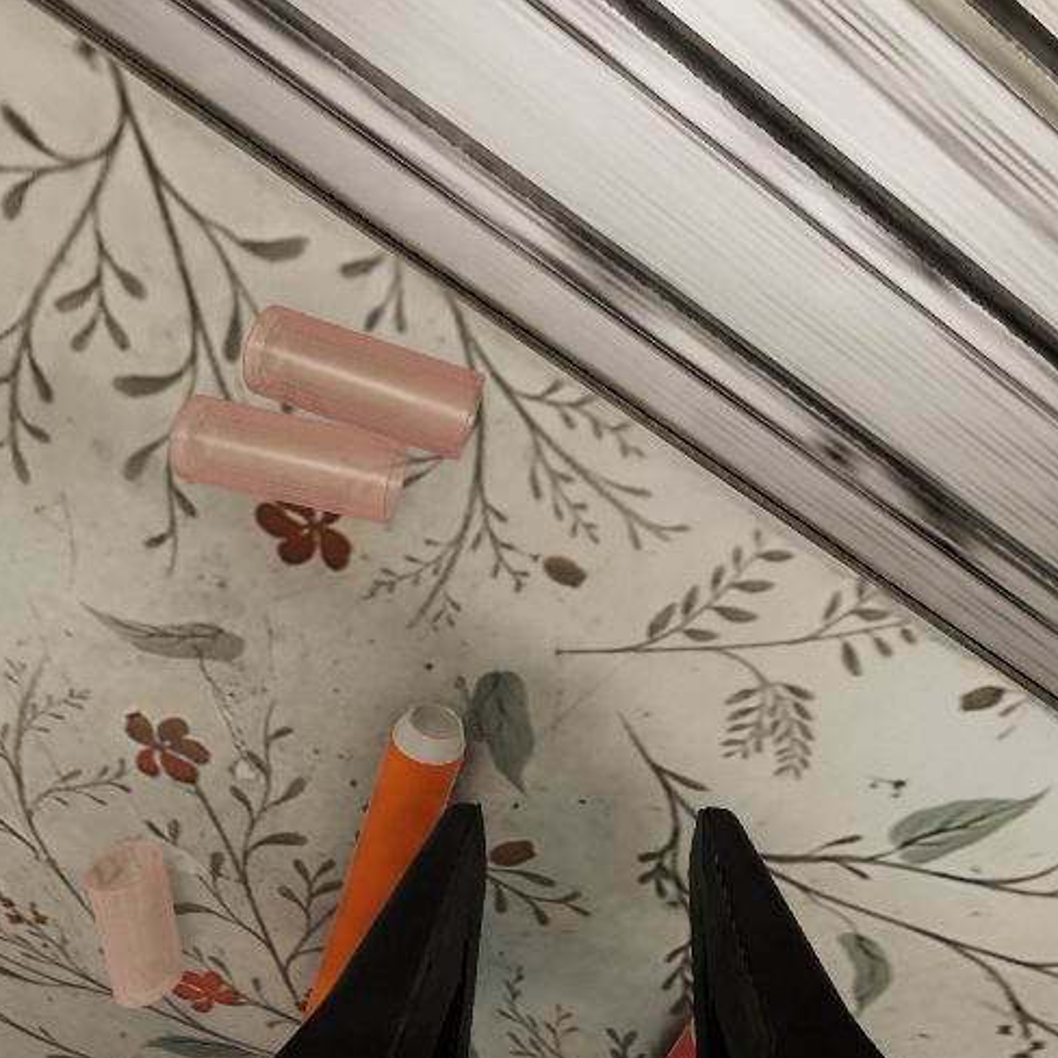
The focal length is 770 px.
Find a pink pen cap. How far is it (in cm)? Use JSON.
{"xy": [152, 952], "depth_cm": 17.1}
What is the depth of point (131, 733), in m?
0.165
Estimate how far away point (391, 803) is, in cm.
15.0
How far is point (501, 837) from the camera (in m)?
0.173
